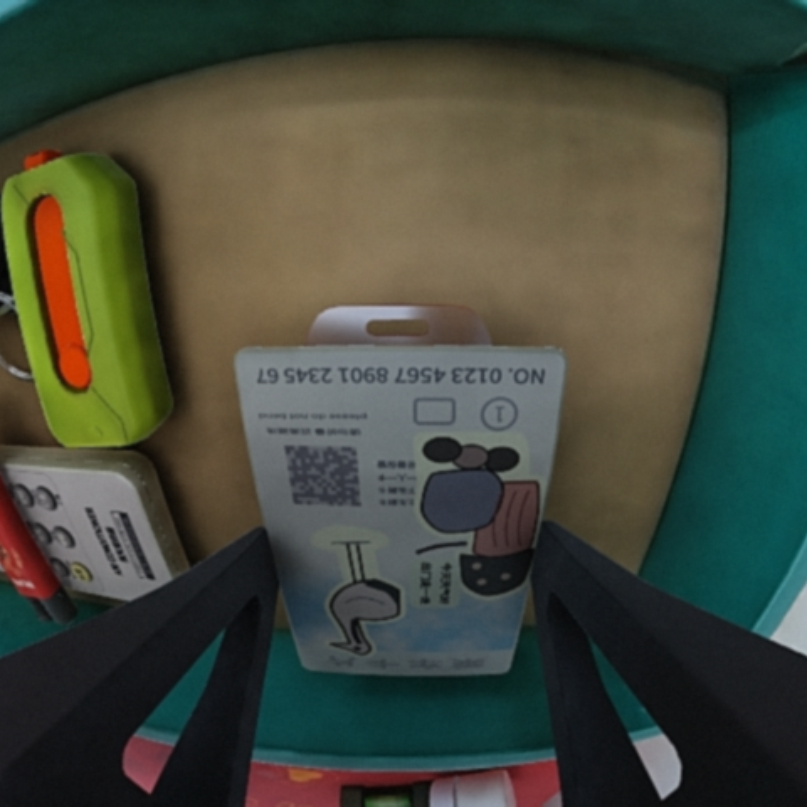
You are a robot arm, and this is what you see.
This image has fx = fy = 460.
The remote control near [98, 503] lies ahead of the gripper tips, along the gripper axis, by 0.015 m.
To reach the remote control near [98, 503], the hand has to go left.
